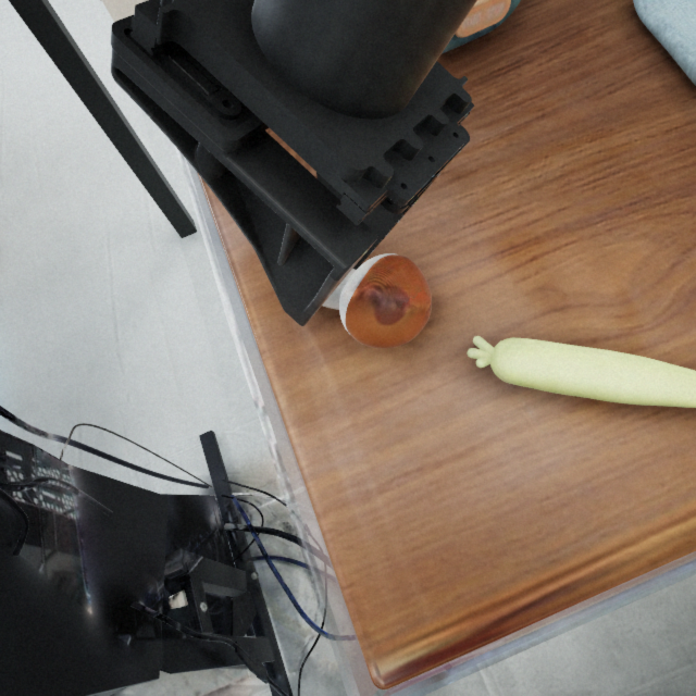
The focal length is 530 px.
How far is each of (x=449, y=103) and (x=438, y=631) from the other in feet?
0.65

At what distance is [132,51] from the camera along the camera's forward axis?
0.519ft

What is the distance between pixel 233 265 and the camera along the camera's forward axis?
0.976 feet

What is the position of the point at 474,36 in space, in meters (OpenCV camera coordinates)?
(0.080, -0.196, 0.336)

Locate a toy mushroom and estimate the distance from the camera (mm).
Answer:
[381,293], 221 mm

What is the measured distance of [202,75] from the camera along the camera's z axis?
0.547ft

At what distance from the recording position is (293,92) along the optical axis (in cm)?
15.6

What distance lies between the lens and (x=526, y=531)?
8.39 inches

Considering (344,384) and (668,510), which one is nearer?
(668,510)

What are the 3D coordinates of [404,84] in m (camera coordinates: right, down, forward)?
(0.017, -0.078, 0.158)

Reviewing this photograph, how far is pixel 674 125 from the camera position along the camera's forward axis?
0.943 ft

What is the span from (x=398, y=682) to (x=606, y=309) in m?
0.18

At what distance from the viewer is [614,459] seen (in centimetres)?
21.9

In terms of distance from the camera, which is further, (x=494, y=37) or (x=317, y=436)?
(x=494, y=37)

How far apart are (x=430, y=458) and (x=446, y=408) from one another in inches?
0.95

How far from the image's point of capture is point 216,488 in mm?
937

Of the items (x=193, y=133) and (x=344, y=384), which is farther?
(x=344, y=384)

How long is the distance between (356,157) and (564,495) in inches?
6.14
